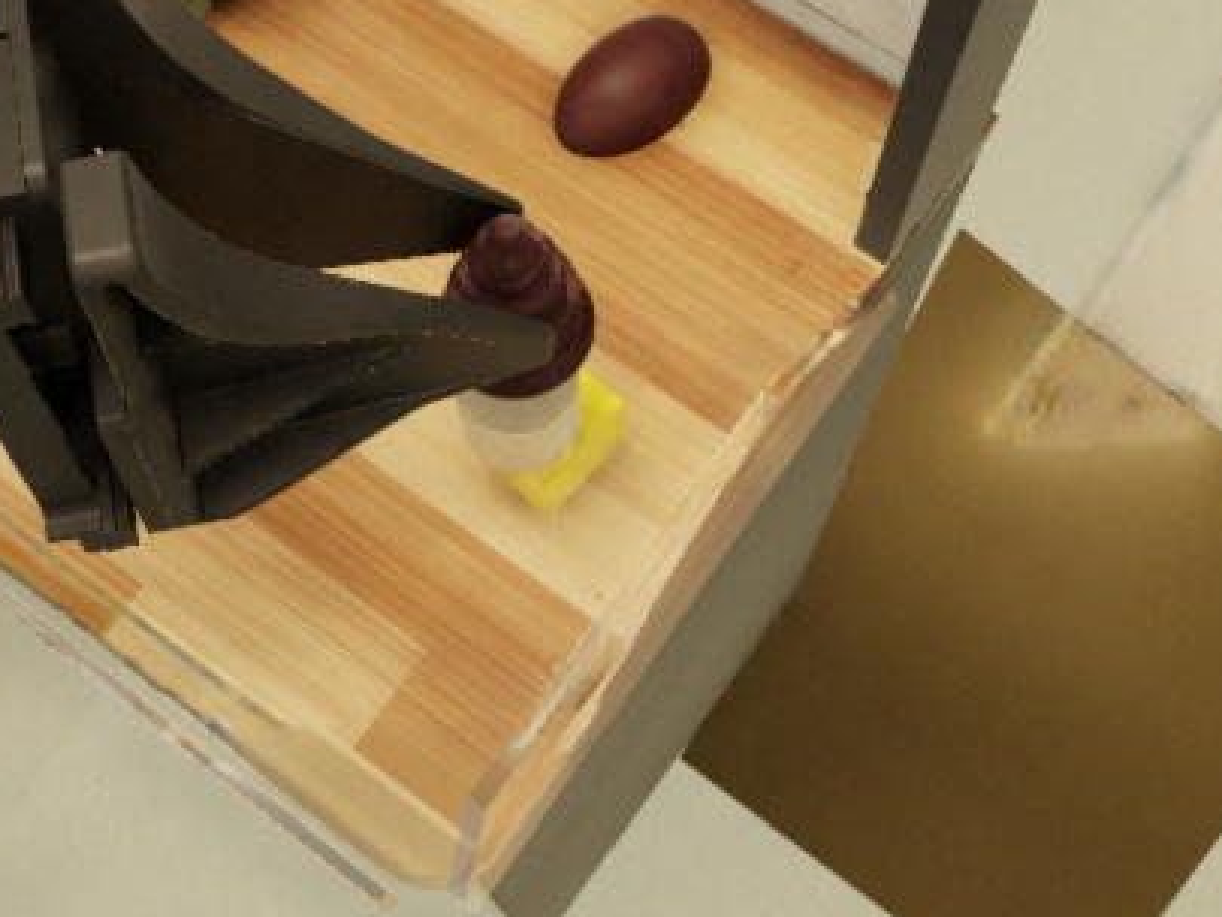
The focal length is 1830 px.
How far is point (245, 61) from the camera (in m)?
0.334
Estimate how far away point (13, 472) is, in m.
0.482
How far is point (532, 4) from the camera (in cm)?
51.2
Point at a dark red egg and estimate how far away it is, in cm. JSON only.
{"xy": [632, 98], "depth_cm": 48.5}
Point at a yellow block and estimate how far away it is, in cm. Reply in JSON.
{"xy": [547, 487], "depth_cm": 44.3}
